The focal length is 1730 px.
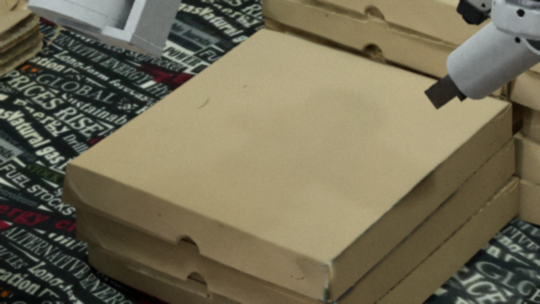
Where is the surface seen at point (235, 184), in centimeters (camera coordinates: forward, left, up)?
(163.7, 3.2, -3.1)

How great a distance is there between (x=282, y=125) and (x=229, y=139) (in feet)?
0.185

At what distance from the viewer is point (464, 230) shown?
1.709 metres

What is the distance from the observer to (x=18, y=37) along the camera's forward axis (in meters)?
2.171

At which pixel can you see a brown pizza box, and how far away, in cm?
[251, 126], 172.2 cm

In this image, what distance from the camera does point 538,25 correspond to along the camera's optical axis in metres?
1.012

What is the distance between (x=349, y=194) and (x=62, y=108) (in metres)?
0.573

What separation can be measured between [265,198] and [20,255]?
33.0cm

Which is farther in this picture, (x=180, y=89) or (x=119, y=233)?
(x=180, y=89)

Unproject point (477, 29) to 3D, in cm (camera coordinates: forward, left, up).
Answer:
(174.3, -21.0, 12.3)

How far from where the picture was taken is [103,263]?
1.742m

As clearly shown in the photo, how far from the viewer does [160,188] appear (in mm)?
1637

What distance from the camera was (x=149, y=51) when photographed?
3.864 ft

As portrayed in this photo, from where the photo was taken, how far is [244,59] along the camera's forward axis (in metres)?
1.839

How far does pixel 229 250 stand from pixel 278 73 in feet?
0.922

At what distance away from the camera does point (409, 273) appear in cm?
164.6

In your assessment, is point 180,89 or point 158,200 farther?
point 180,89

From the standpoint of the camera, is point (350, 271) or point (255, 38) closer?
point (350, 271)
